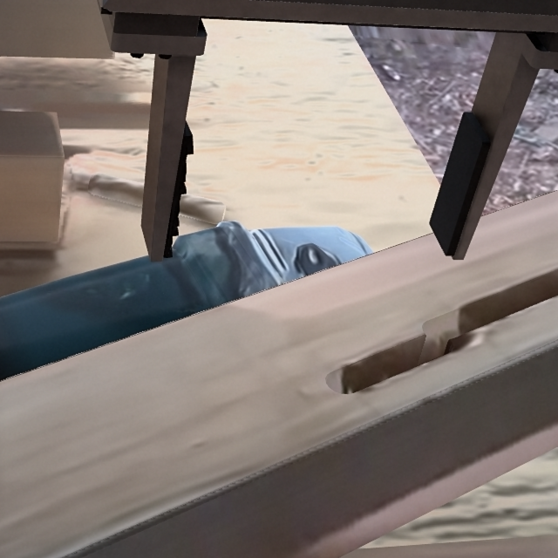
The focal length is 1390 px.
Need the closer of the spot at (227,12) and the spot at (323,459) to the camera.
Answer: The spot at (227,12).
Need the closer of the spot at (213,452) and the spot at (287,286) to the camera.
Answer: The spot at (213,452).
Need the closer of the spot at (268,234) and the spot at (77,493) to the camera.
Answer: The spot at (77,493).
What's the camera's distance to the spot at (108,392), in centimeters?
Answer: Approx. 44.2 cm.
What distance is there between the spot at (268,234) and the spot at (108,392), in centimeters?
Answer: Approx. 18.5 cm.
How far would I have to move to get from the spot at (227,12) to the spot at (287,286) in a straight line, in centimeters?
Answer: Approx. 14.7 cm.
